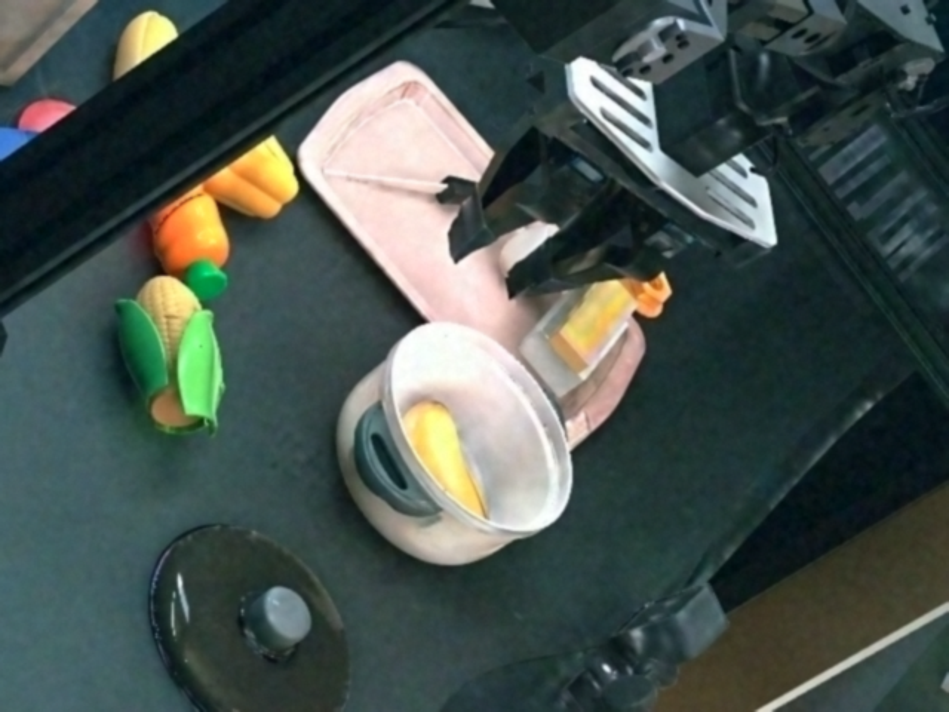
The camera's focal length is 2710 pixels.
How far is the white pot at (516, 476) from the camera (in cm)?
131.4
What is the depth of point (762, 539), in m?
2.140
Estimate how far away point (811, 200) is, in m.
1.748
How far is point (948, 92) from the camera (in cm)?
193.1
